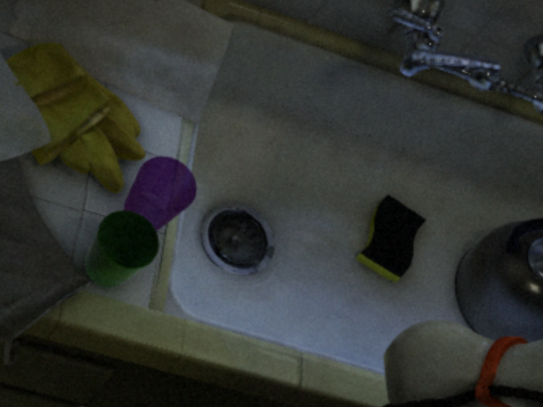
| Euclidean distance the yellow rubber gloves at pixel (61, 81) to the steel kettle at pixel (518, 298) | 0.74 m. |
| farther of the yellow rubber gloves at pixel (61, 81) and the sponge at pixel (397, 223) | The sponge. |
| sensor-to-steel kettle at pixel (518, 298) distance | 2.48 m. |
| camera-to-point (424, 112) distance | 2.56 m. |
